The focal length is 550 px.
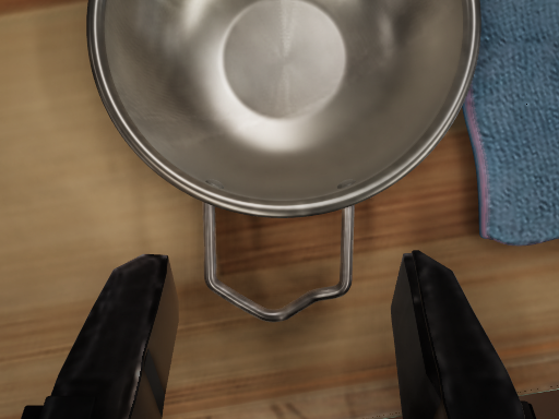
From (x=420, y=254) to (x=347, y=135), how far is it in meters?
0.048

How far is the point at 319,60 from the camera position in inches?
6.42

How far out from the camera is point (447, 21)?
14.3 cm

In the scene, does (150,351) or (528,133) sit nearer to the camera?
(150,351)

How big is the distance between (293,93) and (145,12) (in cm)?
4.7

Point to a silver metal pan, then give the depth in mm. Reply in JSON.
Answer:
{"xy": [263, 114], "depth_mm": 162}

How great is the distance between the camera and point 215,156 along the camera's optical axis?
153 millimetres

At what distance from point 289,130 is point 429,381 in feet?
0.278

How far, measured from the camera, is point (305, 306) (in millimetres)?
133

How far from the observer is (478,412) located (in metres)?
0.095

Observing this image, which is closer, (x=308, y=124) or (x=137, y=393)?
(x=137, y=393)

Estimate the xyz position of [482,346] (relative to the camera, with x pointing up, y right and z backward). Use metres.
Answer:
(-0.026, 0.039, -0.105)

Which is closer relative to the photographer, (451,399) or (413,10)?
(451,399)

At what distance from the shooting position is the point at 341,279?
13.2 centimetres

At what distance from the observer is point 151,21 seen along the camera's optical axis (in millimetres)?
153

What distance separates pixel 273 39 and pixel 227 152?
0.037m

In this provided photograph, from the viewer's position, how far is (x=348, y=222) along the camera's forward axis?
13.4 cm

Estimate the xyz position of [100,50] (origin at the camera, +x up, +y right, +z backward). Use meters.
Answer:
(0.039, -0.044, -0.135)
